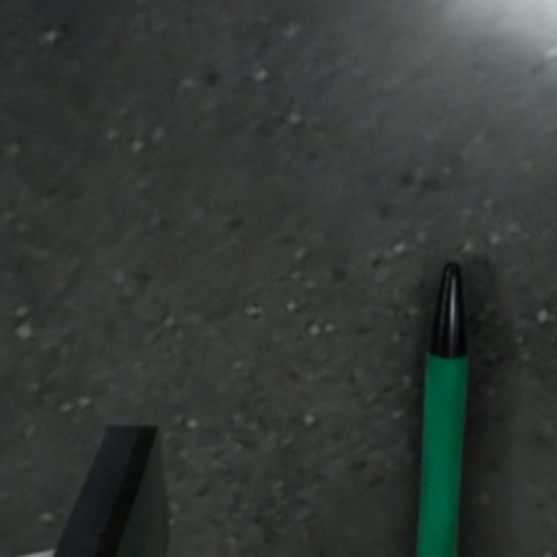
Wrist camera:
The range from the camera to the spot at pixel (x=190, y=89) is 21 cm.
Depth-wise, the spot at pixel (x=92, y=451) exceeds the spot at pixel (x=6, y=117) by 4 cm.
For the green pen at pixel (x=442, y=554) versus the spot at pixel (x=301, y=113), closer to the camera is the spot at pixel (x=301, y=113).
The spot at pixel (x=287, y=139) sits 21 cm from the camera.
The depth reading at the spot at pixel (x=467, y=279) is 23 cm.
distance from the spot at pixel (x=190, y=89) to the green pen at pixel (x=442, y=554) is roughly 13 cm
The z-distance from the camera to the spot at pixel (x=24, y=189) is 22 cm.
